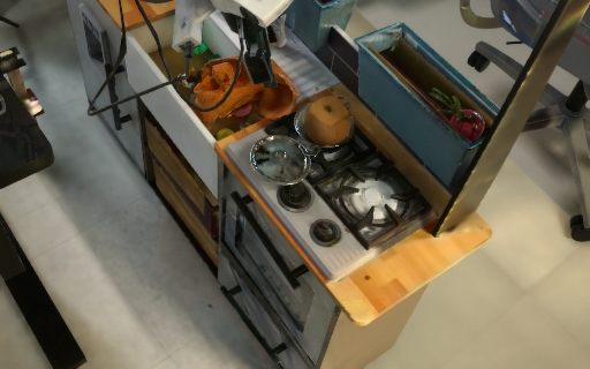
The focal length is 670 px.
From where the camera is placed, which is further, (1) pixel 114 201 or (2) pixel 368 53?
(1) pixel 114 201

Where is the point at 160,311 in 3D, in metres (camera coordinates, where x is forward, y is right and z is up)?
(1.557, -0.314, -0.297)

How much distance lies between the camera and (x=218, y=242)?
1434 mm

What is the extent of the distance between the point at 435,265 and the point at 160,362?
0.737 metres

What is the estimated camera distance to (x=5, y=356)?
1.460m

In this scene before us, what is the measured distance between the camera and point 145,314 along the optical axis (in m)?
1.550

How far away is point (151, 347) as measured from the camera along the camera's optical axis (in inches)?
59.26

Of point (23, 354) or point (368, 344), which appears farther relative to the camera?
point (23, 354)

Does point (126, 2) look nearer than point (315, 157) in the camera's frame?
No

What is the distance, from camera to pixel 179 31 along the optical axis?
939 millimetres

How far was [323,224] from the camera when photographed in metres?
1.020

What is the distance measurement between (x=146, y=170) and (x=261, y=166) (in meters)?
0.671

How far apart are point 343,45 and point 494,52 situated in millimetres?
1015

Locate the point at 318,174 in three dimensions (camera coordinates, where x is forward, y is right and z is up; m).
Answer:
(1.096, 0.039, 0.016)

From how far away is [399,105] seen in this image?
1.066m

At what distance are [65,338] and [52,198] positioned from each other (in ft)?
1.321

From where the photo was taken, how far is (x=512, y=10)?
157.6 cm
